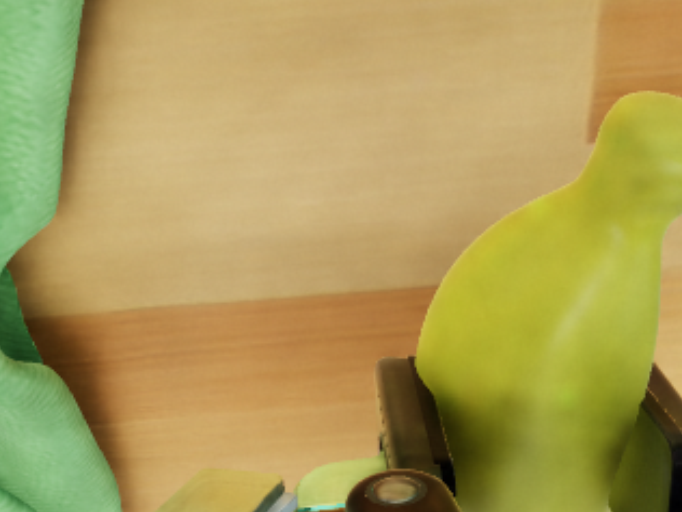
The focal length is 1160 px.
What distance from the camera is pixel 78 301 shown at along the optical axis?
23.4cm

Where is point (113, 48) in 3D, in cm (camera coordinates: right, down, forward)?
(-4.0, -3.6, 20.4)

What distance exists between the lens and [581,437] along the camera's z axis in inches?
5.66

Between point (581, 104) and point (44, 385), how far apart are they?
11.2cm

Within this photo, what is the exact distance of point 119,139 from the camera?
21.4 cm

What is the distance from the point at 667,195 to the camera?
133 millimetres

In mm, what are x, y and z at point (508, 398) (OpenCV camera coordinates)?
(21, 17, 142)

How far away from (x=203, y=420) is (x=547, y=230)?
13.3cm

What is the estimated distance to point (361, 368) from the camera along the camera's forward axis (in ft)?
0.817

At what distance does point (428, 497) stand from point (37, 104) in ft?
0.349

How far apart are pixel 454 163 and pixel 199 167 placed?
48mm

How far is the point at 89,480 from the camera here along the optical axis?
0.793ft

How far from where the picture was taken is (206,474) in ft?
0.404

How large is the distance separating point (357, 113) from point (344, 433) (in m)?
0.080

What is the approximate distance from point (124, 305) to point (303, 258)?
0.038m

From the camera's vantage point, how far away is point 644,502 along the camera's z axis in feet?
0.481

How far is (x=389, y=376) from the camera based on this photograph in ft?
0.522

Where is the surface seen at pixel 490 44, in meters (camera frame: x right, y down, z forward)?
(0.027, -0.038, 0.209)
